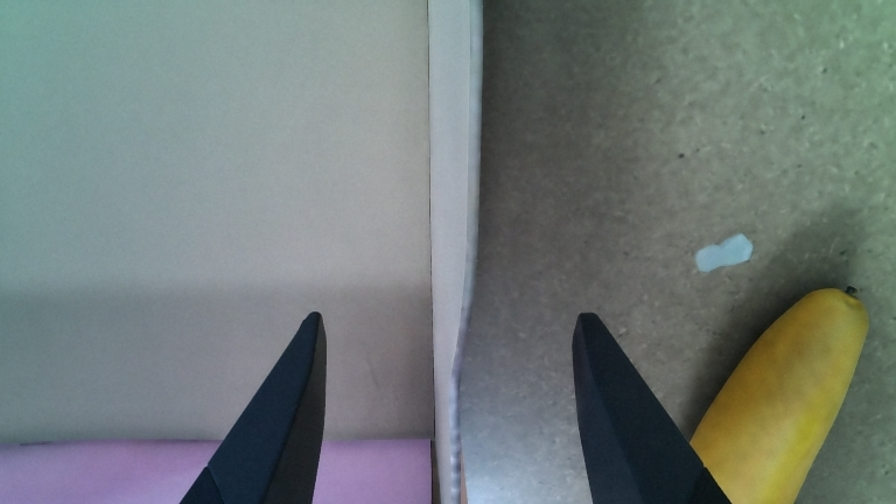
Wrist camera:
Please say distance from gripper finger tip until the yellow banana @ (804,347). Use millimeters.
134mm
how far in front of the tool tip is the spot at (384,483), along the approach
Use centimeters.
3.1cm
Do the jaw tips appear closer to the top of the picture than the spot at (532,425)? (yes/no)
yes
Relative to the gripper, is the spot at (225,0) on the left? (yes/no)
yes
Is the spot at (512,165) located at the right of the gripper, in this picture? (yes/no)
yes
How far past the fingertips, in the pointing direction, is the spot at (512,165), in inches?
3.4in
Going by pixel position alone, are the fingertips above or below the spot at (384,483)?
above
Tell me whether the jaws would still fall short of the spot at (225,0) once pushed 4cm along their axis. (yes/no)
yes
